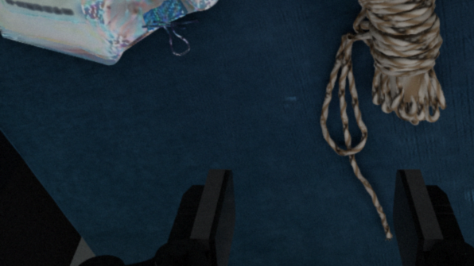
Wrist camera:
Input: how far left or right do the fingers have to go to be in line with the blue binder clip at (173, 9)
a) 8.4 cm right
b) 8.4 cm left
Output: b
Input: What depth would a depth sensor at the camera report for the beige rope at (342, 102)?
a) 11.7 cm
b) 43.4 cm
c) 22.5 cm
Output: b
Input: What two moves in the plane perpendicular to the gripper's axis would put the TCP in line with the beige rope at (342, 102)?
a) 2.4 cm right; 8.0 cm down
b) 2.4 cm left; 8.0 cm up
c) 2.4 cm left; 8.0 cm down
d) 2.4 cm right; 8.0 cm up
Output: a
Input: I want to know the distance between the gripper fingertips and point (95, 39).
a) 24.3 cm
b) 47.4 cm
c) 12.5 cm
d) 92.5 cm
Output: a
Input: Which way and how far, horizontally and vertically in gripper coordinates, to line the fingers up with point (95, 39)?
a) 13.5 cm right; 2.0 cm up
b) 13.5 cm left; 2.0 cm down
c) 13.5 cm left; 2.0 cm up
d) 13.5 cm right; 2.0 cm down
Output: b
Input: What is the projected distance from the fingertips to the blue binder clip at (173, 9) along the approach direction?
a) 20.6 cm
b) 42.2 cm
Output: a
